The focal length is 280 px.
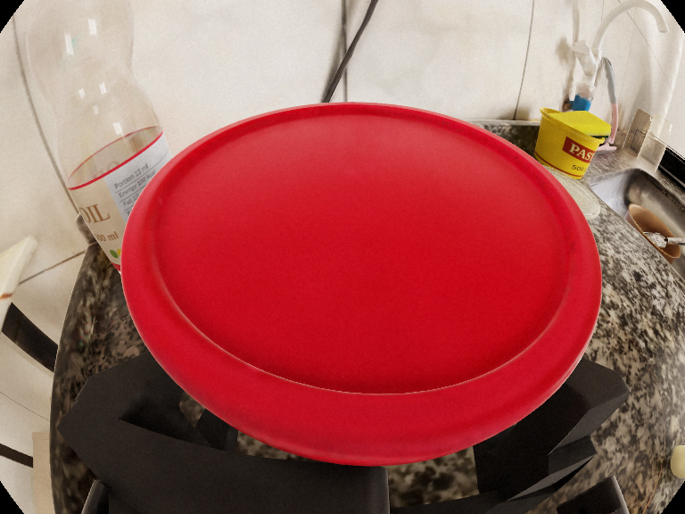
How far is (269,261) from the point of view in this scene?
0.043m

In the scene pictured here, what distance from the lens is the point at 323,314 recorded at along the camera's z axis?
0.119 feet

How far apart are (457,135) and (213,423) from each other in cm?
13.3

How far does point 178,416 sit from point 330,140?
0.283 feet

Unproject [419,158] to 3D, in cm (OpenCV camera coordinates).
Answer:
(2.0, -2.5, 6.7)

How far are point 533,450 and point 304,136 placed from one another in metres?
0.110

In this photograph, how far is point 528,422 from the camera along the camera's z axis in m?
0.055

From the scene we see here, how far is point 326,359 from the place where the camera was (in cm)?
3.2

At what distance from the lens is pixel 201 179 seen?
6.1cm

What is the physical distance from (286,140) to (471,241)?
5.8 centimetres

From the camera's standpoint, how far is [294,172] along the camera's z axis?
0.061 metres

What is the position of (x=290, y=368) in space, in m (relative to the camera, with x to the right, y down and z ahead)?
(-0.006, 0.013, 0.031)

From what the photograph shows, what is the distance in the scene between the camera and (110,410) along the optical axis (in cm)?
3.8

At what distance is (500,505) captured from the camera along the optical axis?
0.174ft

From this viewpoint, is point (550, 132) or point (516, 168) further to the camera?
point (550, 132)

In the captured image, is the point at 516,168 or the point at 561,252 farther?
the point at 516,168

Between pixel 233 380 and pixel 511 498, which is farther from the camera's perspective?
pixel 511 498
